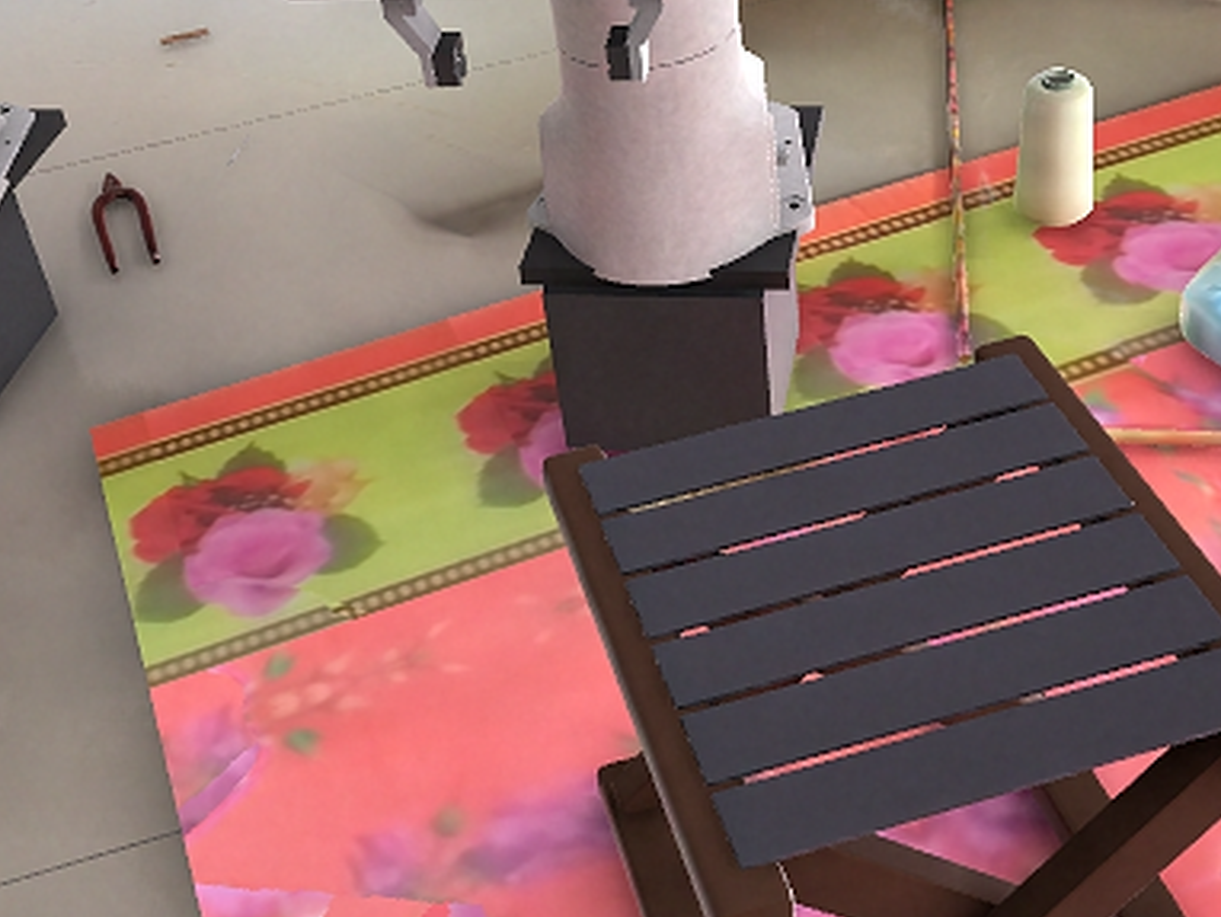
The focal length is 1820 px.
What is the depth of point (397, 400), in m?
1.284
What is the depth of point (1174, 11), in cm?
160.5
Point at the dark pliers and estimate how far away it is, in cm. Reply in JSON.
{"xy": [135, 196], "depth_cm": 153.9}
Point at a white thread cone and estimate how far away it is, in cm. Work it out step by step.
Location: (1056, 199)
Opposite edges: (1053, 70), (1053, 226)
Span in pixels = 226 - 70 = 156 px
True span ≈ 11.5 cm
Depth = focal length × true span / span in pixels = 1820 × 11.5 / 156 = 134.2 cm
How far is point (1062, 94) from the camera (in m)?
1.303
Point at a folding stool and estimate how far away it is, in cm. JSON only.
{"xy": [685, 832], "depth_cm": 66.0}
